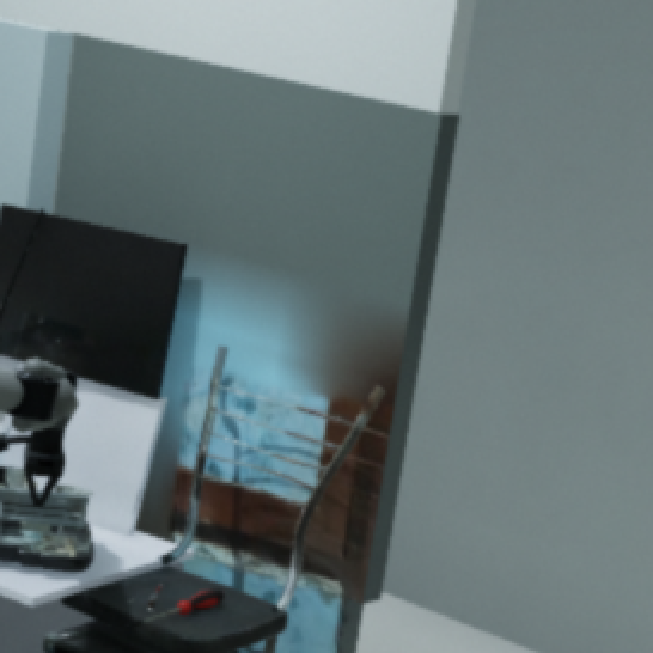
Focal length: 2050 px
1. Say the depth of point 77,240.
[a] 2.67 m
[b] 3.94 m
b
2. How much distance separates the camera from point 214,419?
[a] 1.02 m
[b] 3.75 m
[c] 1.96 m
b
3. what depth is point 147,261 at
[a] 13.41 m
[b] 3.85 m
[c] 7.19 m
b
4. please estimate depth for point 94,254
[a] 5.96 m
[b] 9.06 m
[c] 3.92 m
c
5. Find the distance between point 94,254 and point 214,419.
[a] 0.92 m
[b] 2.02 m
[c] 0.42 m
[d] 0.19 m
c
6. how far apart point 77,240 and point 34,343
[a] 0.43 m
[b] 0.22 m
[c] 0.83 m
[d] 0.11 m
b
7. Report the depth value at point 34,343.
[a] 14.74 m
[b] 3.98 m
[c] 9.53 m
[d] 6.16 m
b
